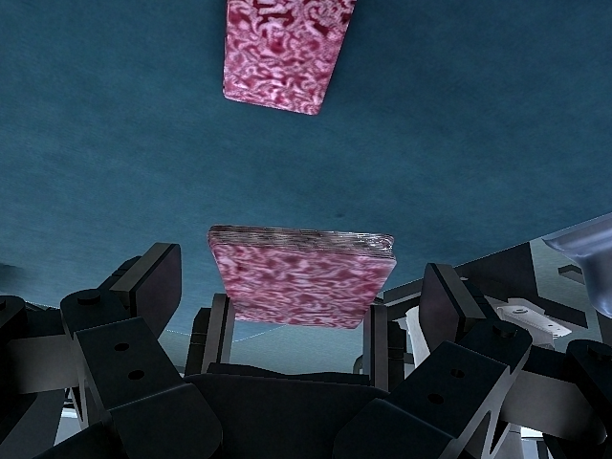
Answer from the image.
Query: whats closer to the camera the spot at (333, 170) or the pink marbled block located at (309, 277)
Result: The pink marbled block located at (309, 277) is nearer.
Query: How far is the spot at (517, 294) from me, looking through this camera? I need it in centimeters.
Result: About 54.9 centimetres from the camera.
Query: What distance is the spot at (295, 217) from the camera at? I need it in centimeters.
Result: Somewhere near 42.4 centimetres.
